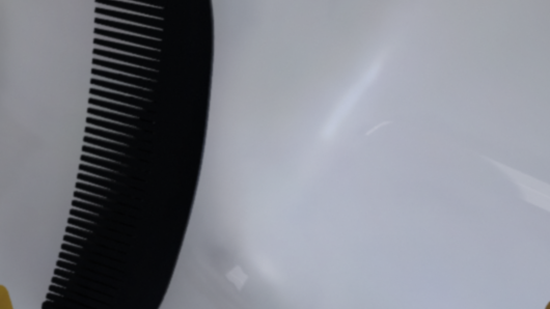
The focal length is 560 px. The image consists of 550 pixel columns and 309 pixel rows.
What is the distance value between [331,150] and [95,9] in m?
0.106

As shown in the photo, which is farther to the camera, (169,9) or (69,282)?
(69,282)

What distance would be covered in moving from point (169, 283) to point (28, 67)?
7.7 cm

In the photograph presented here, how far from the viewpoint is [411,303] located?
0.177 meters

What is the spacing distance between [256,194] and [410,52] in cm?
10.0

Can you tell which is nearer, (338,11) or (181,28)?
(181,28)

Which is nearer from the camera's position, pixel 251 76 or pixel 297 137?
pixel 251 76

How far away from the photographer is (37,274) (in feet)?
0.582

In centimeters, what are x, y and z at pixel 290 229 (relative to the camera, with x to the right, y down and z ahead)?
(0.5, 2.5, 18.7)

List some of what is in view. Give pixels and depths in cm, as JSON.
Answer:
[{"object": "black comb", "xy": [137, 215], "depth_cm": 16.1}]

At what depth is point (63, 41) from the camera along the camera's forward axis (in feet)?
0.540

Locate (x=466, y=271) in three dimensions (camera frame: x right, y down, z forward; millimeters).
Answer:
(67, 41, 195)

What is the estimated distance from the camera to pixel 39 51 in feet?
0.548

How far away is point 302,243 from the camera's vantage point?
18.5 cm

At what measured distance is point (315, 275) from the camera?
176mm

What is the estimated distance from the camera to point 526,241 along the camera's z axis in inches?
8.41

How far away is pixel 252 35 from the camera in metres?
0.175

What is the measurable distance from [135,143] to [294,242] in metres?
0.062
